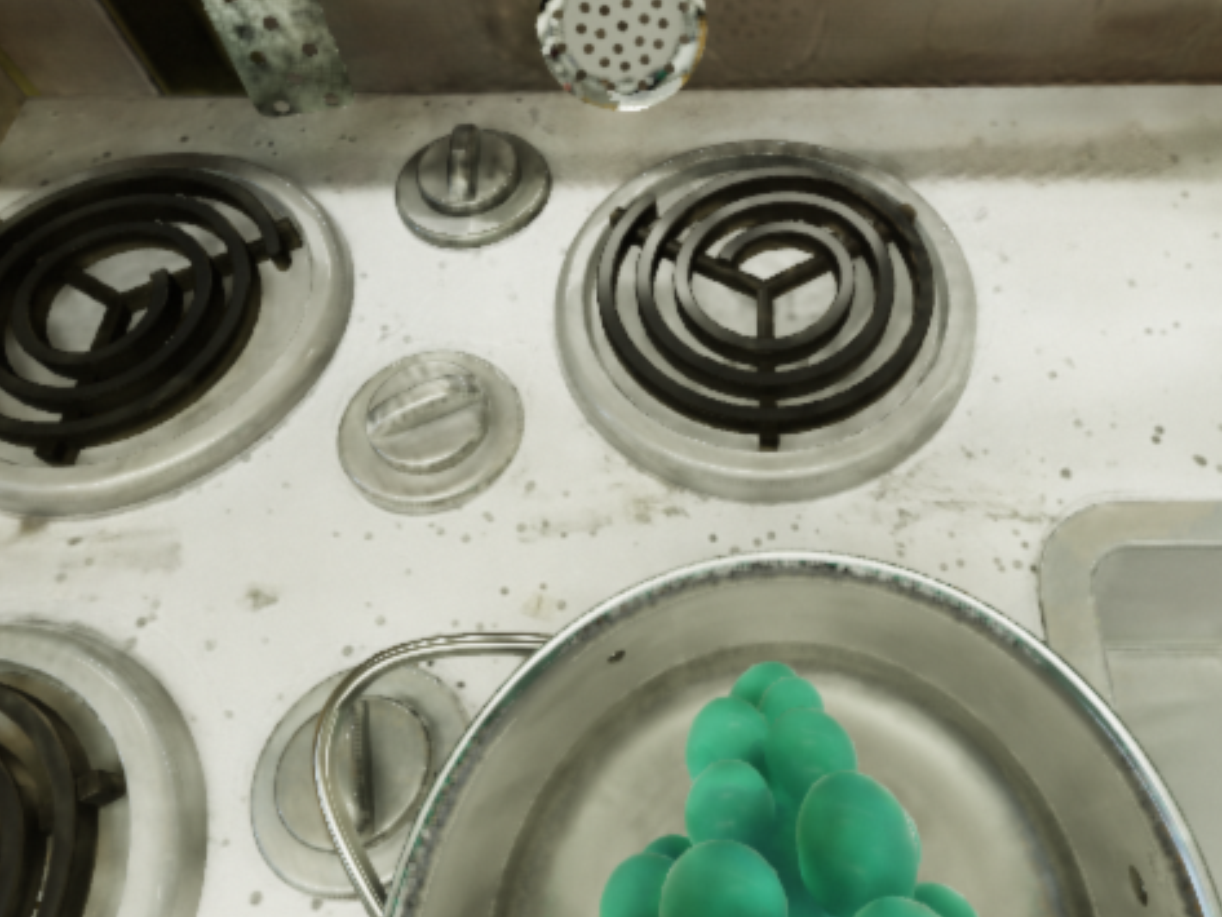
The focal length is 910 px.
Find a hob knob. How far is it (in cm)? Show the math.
Position in the image: (412, 406)
Edge pixels: (364, 418), (490, 418)
Size in pixels = 490 − 364 = 126 px
Real size ≈ 3.5 cm
Depth = focal length × real size ÷ size in pixels = 910 × 3.5 ÷ 126 = 25.3 cm
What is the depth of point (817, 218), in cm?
30.0
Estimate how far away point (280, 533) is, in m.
0.26
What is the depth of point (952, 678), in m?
0.19
